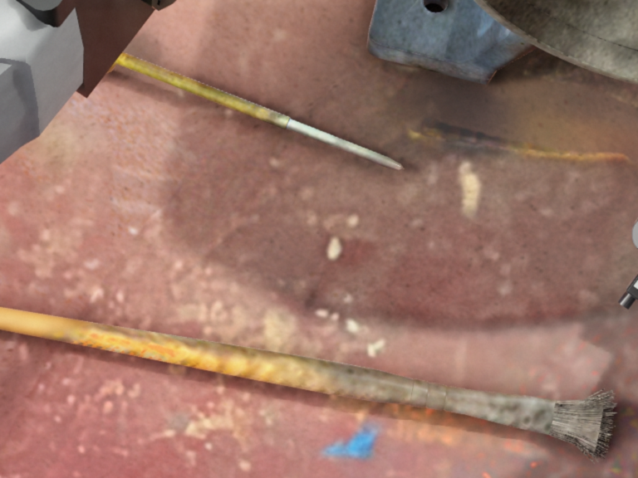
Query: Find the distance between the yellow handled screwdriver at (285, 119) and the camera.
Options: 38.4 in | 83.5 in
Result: 38.4 in
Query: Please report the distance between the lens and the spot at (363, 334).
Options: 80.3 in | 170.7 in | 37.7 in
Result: 37.7 in
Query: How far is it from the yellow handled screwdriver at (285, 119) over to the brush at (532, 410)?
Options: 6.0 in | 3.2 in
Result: 6.0 in
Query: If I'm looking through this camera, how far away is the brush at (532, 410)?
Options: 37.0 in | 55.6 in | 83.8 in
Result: 37.0 in
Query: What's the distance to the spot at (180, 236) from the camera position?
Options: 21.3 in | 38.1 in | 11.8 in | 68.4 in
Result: 38.1 in
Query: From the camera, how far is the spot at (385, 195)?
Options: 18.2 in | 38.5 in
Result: 38.5 in
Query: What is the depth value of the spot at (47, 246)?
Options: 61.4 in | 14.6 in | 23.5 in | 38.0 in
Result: 38.0 in
